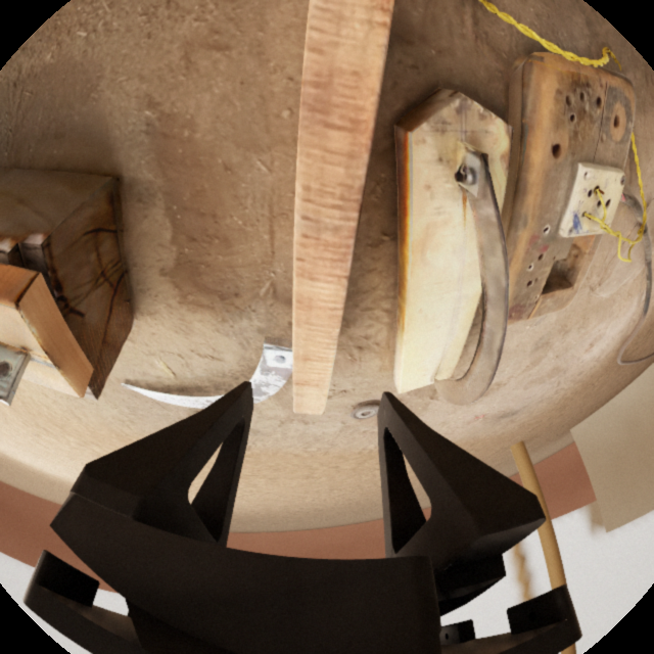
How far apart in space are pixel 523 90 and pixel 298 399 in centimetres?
28.9

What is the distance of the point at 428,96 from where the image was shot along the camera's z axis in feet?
0.465

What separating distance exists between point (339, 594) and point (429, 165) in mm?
205

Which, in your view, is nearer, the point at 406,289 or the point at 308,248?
the point at 308,248

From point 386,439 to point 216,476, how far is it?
0.065m

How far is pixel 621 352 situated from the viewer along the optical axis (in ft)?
1.843

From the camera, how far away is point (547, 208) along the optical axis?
0.168m

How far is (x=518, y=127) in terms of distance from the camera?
0.137m

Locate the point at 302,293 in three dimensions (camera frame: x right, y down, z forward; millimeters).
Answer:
(-12, -17, 146)

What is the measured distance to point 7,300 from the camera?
72 mm

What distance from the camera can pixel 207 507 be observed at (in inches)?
3.14

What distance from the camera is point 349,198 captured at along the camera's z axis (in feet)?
0.351

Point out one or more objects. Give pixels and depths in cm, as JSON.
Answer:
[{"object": "yellowish board", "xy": [442, 150], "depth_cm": 15.0}, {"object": "reddish board", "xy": [352, 73], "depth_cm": 7.0}]

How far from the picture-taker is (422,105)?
0.142m

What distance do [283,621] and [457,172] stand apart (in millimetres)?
222

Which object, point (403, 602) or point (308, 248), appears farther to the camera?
point (308, 248)

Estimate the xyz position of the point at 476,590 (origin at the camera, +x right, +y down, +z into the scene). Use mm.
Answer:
(43, 76, 49)

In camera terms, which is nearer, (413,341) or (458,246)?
(458,246)
